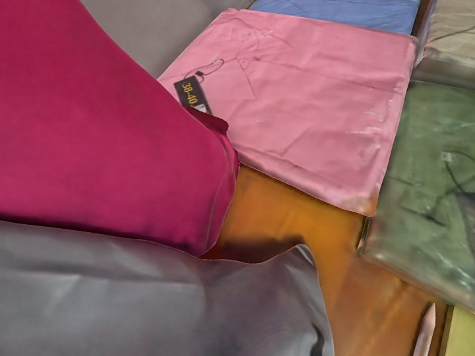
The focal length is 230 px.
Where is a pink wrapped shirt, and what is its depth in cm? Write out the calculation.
Position in the image: (294, 82)
Endpoints: (169, 66), (397, 128)
Span in pixels = sqrt((397 - 169)^2 + (128 - 66)^2) = 236 px
Actual span ≈ 29.7 cm
Distance from the camera = focal length * actual span / span in pixels = 230 * 29.7 / 236 = 28.9 cm
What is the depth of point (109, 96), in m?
0.115
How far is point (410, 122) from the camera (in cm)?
25.5
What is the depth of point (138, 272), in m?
0.097
